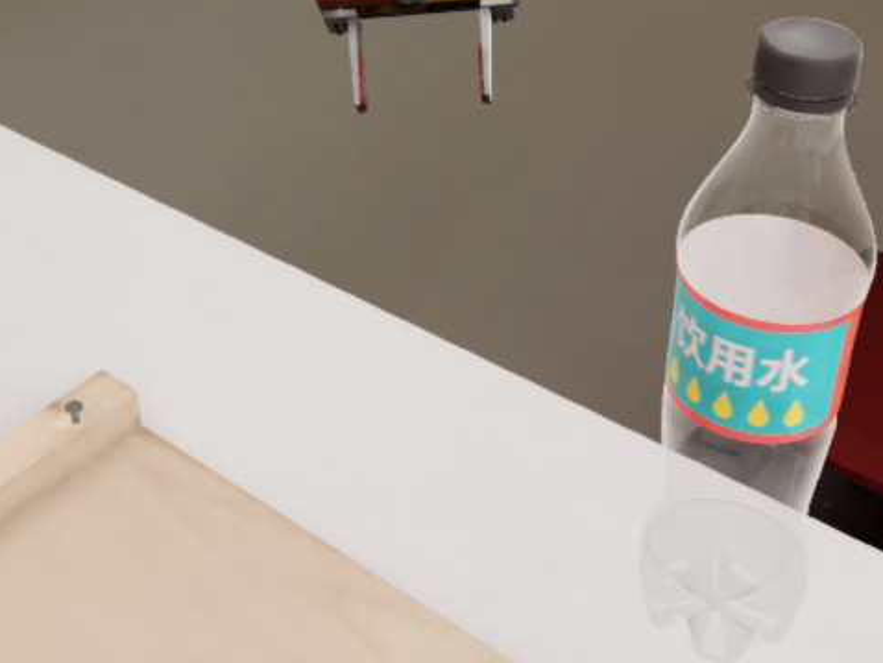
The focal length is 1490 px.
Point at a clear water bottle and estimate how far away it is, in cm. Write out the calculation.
Location: (736, 527)
Edge pixels: (667, 359), (843, 384)
Span in pixels = √((843 - 667)² + (384 - 359)²) = 178 px
True span ≈ 5.6 cm
Distance from the camera = focal length · true span / span in pixels = 1490 · 5.6 / 178 = 46.9 cm
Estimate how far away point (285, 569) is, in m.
0.57
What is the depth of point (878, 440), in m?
1.16
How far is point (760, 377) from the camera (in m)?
0.47
